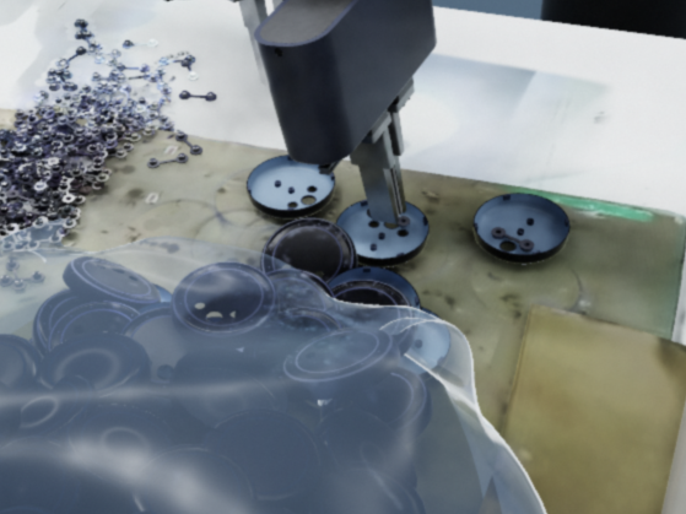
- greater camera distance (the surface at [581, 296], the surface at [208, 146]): The surface at [208, 146]
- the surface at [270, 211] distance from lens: 32.6 in
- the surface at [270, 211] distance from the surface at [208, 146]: 4.2 in
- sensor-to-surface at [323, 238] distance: 30.2 in
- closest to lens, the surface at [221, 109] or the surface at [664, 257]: The surface at [664, 257]
